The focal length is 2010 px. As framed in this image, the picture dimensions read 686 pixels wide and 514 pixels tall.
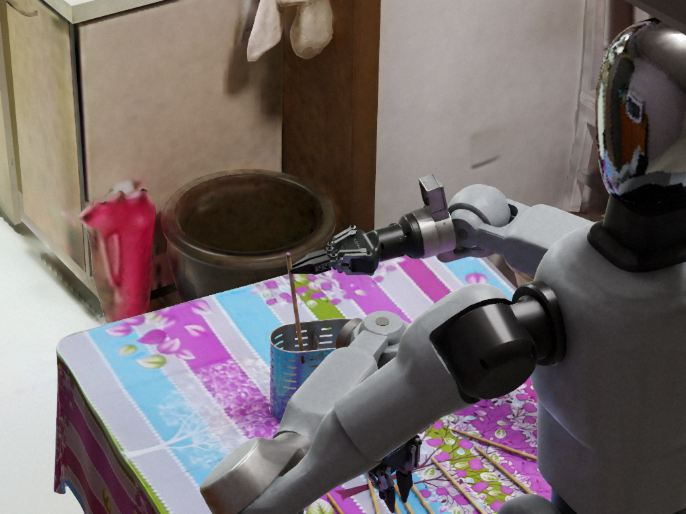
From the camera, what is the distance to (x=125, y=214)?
440.2 cm

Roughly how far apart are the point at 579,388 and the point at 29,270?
101.60 inches

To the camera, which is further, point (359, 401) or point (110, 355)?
point (110, 355)

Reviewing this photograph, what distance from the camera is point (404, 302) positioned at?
3.398m

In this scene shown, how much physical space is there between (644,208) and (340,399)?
423 millimetres

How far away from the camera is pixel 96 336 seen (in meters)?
3.288

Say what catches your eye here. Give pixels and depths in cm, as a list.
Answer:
- wooden chopstick (299, 336): 304.9 cm

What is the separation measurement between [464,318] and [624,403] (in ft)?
0.727

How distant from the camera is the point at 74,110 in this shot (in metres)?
4.329

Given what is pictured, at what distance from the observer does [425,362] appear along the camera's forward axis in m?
2.331

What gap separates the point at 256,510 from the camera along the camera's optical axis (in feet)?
7.845

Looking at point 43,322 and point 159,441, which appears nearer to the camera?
point 159,441

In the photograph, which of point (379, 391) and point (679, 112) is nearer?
point (679, 112)

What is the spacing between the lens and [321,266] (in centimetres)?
297.7

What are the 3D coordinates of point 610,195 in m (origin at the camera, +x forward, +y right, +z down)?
(2.367, 0.315, -0.072)

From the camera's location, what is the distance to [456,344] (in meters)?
2.328

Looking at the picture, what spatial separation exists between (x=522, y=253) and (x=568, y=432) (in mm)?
534

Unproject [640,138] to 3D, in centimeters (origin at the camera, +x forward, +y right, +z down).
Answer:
(225.3, 33.3, -13.3)
